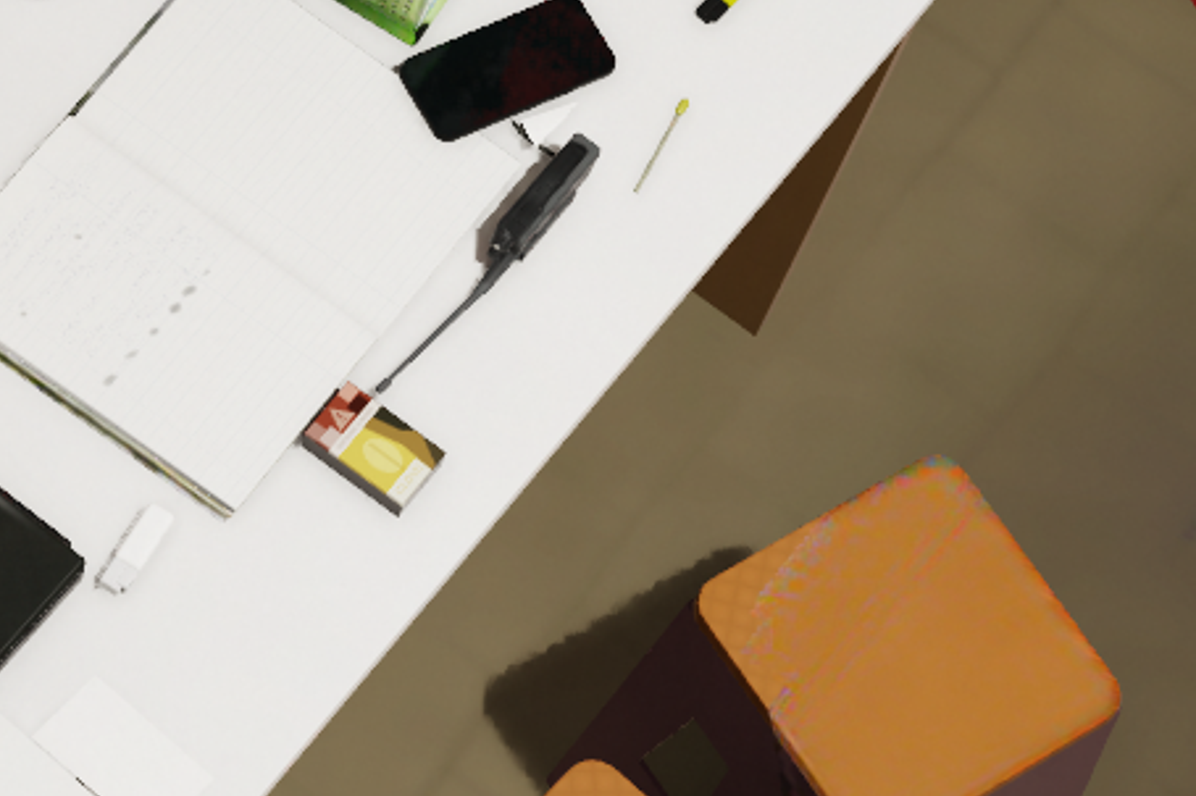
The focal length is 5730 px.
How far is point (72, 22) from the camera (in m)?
4.38
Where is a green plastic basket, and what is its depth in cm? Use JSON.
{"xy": [361, 3], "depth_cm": 440.6}
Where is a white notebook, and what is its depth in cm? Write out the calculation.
Position in the image: (206, 130)
Endpoints: (70, 110), (365, 352)
Span in the image = √((365 - 70)² + (352 - 110)²) = 382 px
Real span ≈ 29.4 cm
Depth = focal length · real span / span in the image = 5730 · 29.4 / 382 = 441.0 cm
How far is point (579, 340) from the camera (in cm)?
433.6
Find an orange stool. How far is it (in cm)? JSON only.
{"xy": [929, 689], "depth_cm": 462.2}
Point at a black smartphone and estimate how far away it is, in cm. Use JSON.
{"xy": [561, 56], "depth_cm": 441.6}
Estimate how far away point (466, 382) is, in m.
4.31
